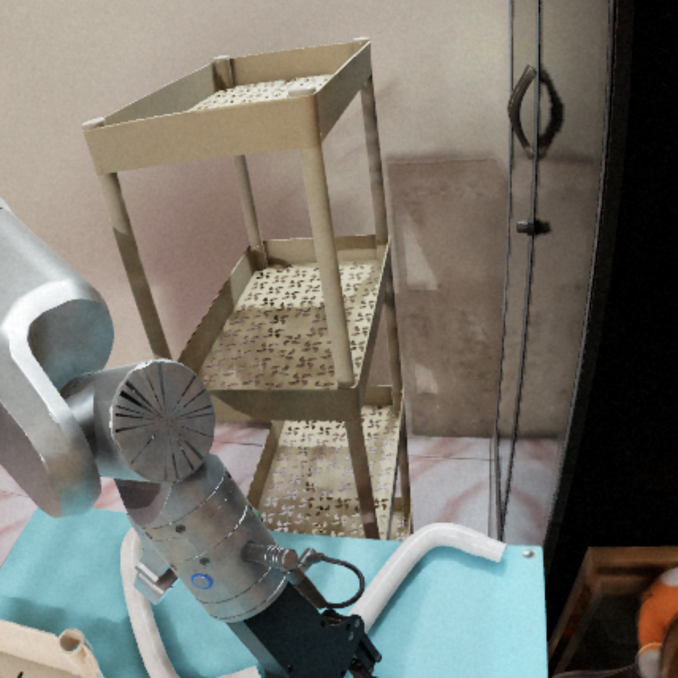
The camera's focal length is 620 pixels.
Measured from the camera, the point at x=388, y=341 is 0.864 m away.
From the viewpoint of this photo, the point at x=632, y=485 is 0.586 m away.
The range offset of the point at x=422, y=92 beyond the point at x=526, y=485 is 0.301 m.
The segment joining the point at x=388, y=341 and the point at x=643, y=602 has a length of 0.483 m.
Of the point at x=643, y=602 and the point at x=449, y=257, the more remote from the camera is the point at x=449, y=257.
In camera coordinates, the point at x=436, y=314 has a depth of 1.440 m.
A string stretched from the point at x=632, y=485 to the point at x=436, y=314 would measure 0.884 m.
